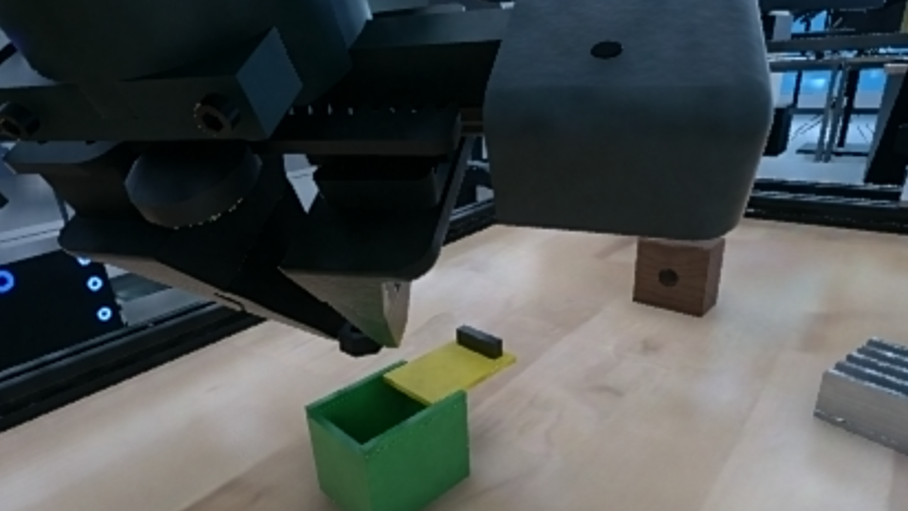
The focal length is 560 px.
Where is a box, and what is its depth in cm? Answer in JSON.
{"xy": [411, 448], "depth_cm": 17.3}
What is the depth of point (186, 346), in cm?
29.9
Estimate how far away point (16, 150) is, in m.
0.11
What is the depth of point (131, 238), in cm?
11.6
